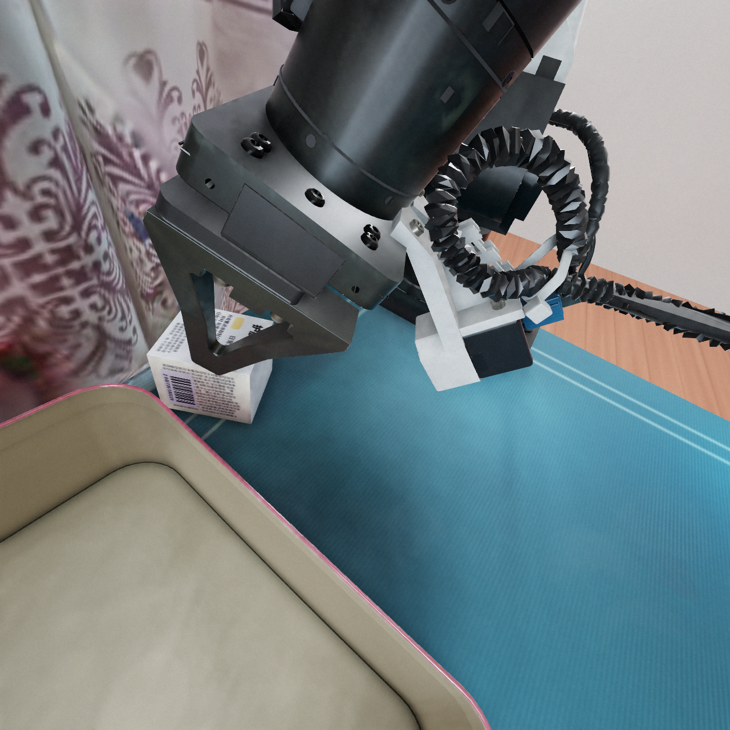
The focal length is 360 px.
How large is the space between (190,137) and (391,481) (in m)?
0.178

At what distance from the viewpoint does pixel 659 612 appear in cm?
18.4

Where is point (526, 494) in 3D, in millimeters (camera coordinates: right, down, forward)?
(97, 78, 217)

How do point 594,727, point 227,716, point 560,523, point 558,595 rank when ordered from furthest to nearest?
point 560,523 → point 558,595 → point 594,727 → point 227,716

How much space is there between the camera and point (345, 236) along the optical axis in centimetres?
9.9

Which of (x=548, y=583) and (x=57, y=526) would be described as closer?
(x=57, y=526)

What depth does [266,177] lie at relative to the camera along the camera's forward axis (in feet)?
0.293

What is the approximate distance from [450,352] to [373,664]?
0.129m

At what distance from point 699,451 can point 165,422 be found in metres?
0.361

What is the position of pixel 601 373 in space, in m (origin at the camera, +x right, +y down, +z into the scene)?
(0.207, 0.008, 0.316)

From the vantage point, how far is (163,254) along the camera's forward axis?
4.26 inches

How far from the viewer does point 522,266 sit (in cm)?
15.2

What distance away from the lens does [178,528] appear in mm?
165

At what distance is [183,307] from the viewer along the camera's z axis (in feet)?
0.441

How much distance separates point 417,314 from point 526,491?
156 millimetres

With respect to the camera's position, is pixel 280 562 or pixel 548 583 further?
pixel 548 583

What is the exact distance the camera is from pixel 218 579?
154 mm

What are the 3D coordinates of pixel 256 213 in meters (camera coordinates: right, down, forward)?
(-0.028, -0.039, 0.093)

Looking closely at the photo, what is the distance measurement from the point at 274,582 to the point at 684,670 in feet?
0.637

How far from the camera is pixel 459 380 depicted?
0.169 meters

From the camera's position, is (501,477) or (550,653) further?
(501,477)

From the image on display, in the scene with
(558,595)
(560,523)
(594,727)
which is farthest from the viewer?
(560,523)

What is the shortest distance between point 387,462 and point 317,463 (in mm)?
41
